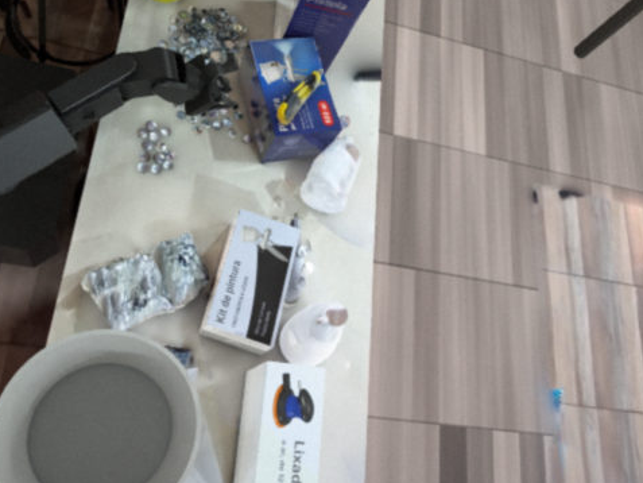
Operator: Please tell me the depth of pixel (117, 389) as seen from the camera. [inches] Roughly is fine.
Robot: about 43 inches
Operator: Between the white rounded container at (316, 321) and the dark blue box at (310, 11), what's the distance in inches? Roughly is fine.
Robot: about 24 inches
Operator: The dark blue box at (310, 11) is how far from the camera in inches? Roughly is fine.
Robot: about 47 inches
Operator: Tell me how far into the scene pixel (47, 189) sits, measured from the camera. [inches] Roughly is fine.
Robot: about 73 inches
